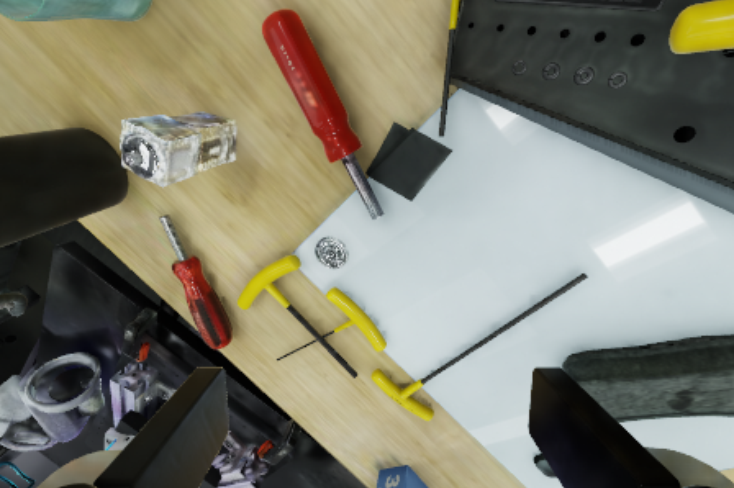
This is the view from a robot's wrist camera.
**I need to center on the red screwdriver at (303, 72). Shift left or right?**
left

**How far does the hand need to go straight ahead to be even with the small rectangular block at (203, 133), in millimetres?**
154

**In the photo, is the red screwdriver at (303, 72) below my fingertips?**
No.

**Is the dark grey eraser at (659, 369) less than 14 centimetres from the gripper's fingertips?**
No.

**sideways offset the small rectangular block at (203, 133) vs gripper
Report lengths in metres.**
0.123 to the left

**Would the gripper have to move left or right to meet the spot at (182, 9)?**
left

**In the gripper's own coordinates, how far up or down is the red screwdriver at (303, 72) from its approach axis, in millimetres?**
134 up

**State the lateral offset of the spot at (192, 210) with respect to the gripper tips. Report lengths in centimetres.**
17.9 to the left

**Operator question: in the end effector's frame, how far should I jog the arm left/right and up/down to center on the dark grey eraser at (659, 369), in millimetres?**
212 to the right / 73 down

